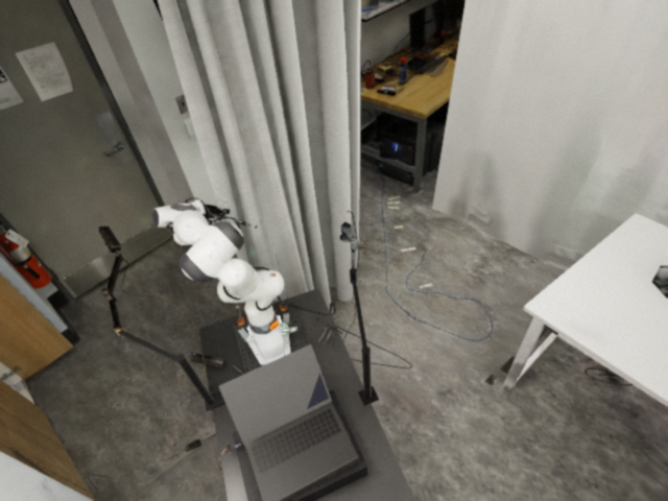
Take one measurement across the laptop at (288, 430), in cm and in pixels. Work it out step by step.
Real size ~ 41.3 cm
Edges: (260, 367), (313, 486)
Size in the image = sqrt((313 - 260)**2 + (486 - 367)**2) = 130 px
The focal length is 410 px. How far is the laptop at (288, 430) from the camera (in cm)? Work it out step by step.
Depth = focal length * real size / size in the image = 410 * 41.3 / 130 = 130.3 cm
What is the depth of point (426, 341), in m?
2.699
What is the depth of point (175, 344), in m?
2.811
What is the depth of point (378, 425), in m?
1.556
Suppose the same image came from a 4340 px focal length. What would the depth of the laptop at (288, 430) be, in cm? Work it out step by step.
Depth = focal length * real size / size in the image = 4340 * 41.3 / 130 = 1378.8 cm
